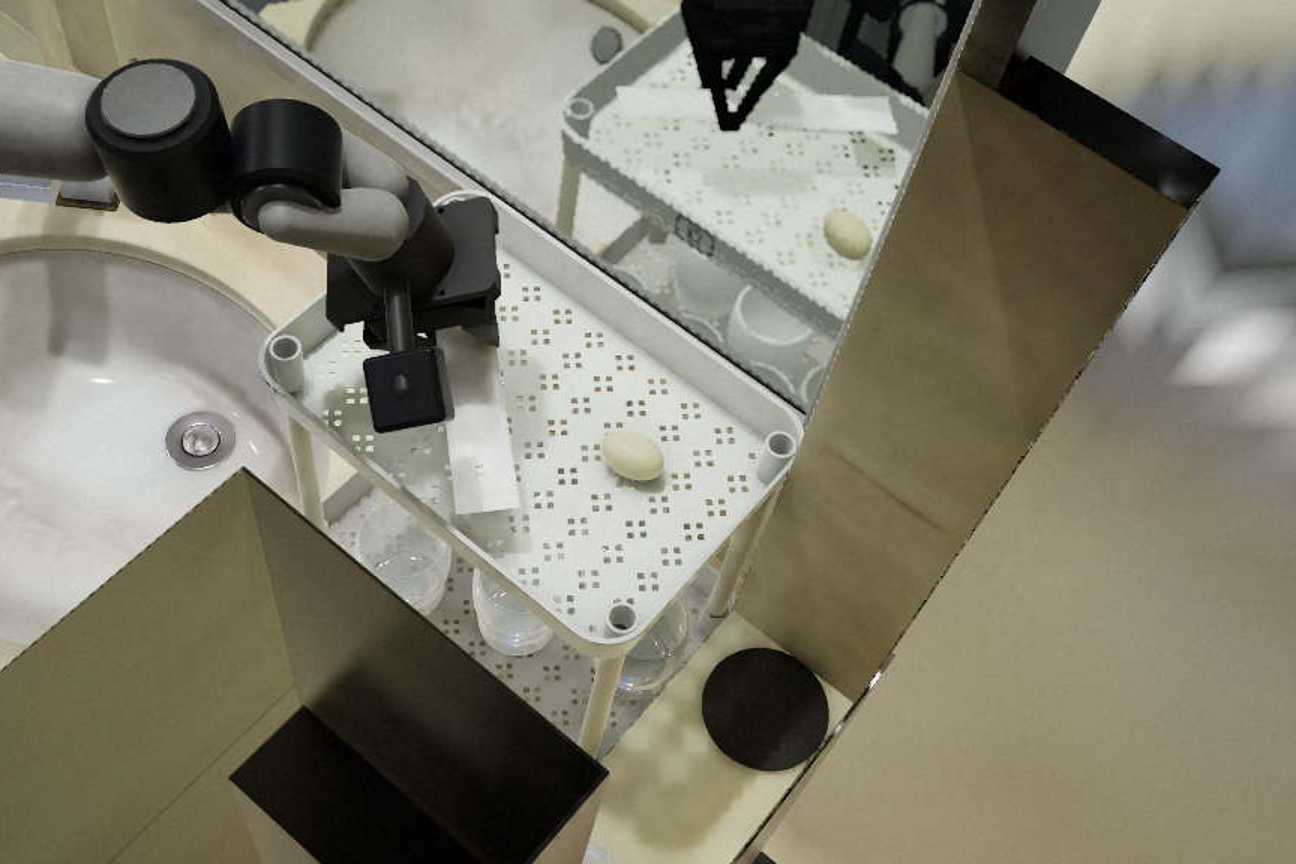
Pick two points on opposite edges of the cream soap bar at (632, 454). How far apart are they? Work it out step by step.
Physical size ≈ 4.1 cm
Edges: (601, 444), (664, 465)
Apparent size = √((664 - 601)² + (465 - 444)²) = 66 px
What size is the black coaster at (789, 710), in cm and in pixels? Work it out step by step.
Physical size ≈ 9.1 cm
Edges: (702, 709), (829, 709)
Apparent size = 829 - 702 = 127 px
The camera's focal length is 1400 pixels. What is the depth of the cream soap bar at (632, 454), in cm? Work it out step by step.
Depth = focal length × physical size / apparent size = 1400 × 4.1 / 66 = 87.0 cm
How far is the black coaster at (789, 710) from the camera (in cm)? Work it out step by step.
Depth = focal length × physical size / apparent size = 1400 × 9.1 / 127 = 100.3 cm
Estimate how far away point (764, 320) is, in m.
0.91
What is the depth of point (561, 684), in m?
1.07
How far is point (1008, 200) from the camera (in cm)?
60.8
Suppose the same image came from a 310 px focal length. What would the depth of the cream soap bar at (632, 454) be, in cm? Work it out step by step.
Depth = focal length × physical size / apparent size = 310 × 4.1 / 66 = 19.3 cm
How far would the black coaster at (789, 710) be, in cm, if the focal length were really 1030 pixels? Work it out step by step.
Depth = focal length × physical size / apparent size = 1030 × 9.1 / 127 = 73.8 cm
